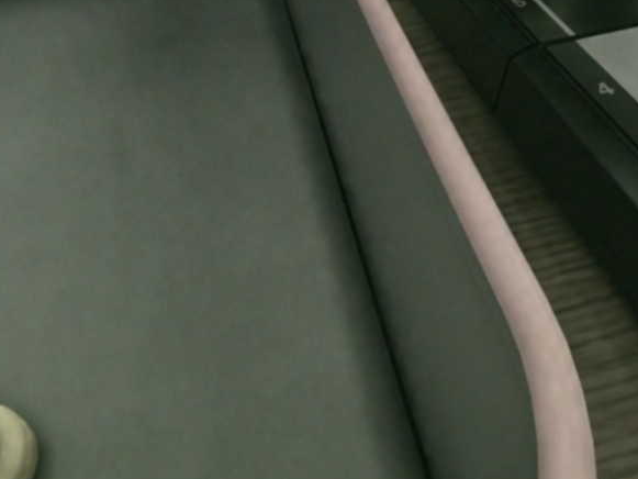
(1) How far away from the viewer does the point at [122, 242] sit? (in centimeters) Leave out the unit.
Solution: 10.0
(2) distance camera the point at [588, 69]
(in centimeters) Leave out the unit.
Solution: 10.3
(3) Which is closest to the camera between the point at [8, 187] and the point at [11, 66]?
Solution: point at [8, 187]
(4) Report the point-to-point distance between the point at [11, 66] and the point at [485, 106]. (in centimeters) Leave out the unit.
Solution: 11.7
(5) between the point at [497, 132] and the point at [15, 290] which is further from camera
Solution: point at [497, 132]
